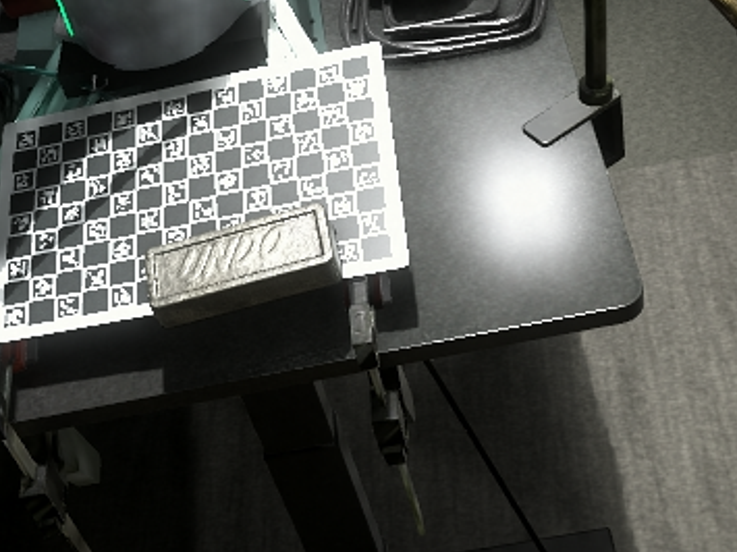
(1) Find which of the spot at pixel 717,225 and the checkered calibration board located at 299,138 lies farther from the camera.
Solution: The spot at pixel 717,225
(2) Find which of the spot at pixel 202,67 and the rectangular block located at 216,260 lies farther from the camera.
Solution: The spot at pixel 202,67
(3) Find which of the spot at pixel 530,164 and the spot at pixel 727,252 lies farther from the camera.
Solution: The spot at pixel 727,252
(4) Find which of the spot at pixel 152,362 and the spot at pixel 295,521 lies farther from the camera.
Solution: The spot at pixel 295,521
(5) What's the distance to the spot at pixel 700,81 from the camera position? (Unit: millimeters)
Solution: Around 2098 millimeters
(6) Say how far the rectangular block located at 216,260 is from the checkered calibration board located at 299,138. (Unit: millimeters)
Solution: Around 128 millimeters
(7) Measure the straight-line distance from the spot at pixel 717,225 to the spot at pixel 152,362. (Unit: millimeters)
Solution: Around 1172 millimeters
